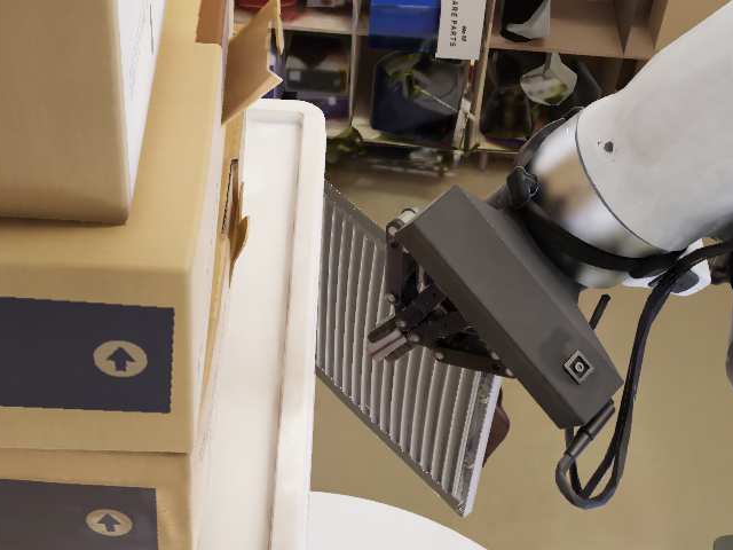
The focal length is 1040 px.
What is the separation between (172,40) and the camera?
43.1 cm

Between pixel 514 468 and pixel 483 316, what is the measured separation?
1967mm

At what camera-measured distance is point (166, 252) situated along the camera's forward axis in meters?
0.346

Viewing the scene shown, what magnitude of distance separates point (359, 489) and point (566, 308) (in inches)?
74.11

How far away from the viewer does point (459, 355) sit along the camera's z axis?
64.2 cm

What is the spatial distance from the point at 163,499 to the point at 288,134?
360 mm

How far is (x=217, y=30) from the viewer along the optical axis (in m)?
0.440

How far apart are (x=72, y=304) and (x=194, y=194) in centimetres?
5.6

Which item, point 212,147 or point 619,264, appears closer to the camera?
point 212,147

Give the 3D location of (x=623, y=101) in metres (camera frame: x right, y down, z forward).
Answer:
(0.125, -0.084, 0.506)

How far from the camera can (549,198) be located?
527 millimetres

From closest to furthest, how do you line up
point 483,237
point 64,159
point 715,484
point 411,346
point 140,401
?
point 64,159 < point 140,401 < point 483,237 < point 411,346 < point 715,484

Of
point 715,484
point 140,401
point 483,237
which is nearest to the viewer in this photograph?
point 140,401

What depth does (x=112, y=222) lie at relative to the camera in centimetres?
35.3

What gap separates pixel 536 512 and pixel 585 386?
1.893 meters

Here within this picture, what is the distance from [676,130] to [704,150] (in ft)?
0.052

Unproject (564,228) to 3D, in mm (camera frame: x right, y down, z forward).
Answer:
(99, -23, 525)

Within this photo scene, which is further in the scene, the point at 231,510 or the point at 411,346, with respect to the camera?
the point at 411,346

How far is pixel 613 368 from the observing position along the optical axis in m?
0.520

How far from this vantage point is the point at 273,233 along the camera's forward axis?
2.189 ft

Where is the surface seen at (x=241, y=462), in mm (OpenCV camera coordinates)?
(-65, 97, 541)

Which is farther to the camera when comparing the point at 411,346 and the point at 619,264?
the point at 411,346

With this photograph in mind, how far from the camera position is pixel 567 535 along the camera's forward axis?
228.4 cm
